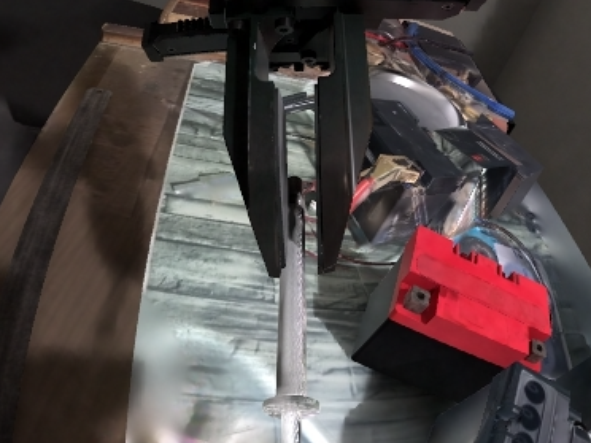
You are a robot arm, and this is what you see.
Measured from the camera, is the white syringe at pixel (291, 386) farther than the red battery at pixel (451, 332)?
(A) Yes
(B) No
(B)
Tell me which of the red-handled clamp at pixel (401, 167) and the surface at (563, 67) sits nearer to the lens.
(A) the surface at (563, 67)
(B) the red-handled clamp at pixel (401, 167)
(B)
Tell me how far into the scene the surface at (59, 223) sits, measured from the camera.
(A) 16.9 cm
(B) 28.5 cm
(B)
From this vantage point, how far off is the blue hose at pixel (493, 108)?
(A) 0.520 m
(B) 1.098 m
(A)
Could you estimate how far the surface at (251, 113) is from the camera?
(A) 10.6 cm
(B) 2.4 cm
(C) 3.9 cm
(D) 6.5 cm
(A)
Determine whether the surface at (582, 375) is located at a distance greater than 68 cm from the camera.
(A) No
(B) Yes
(A)
